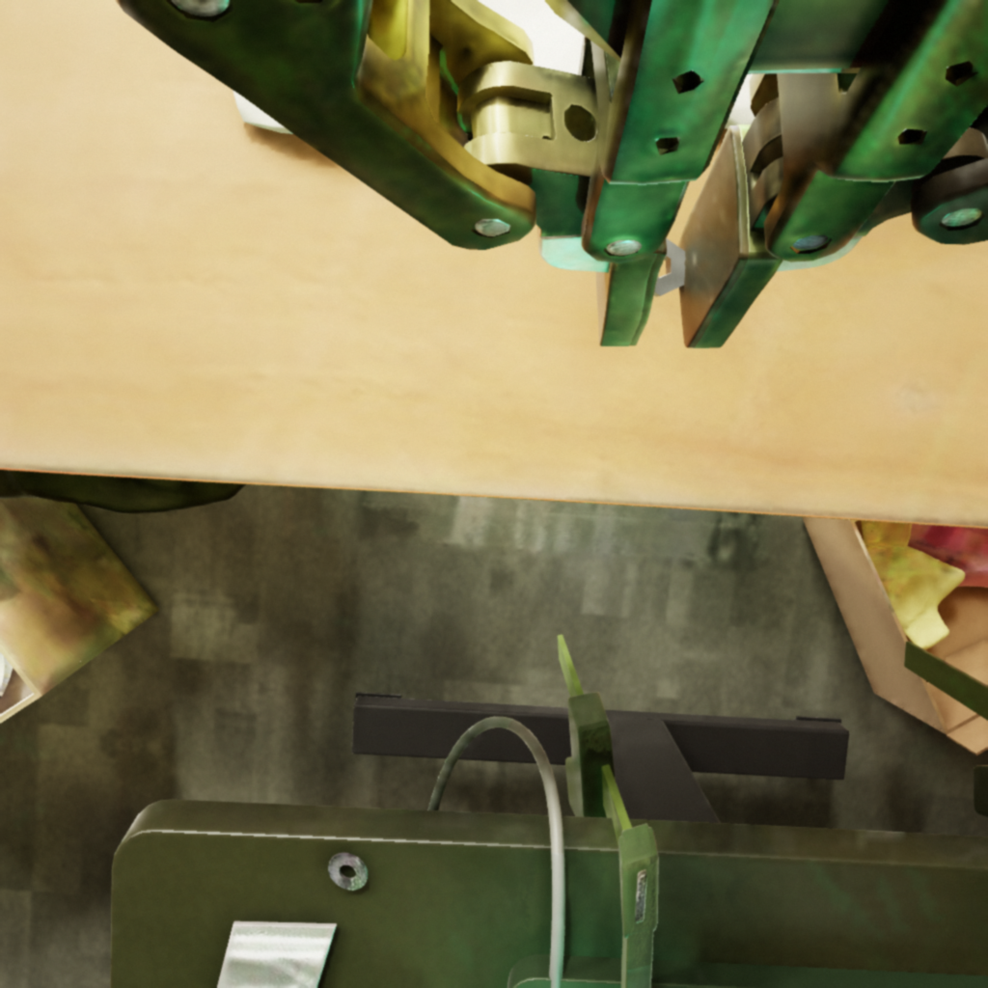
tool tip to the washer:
25.0 cm
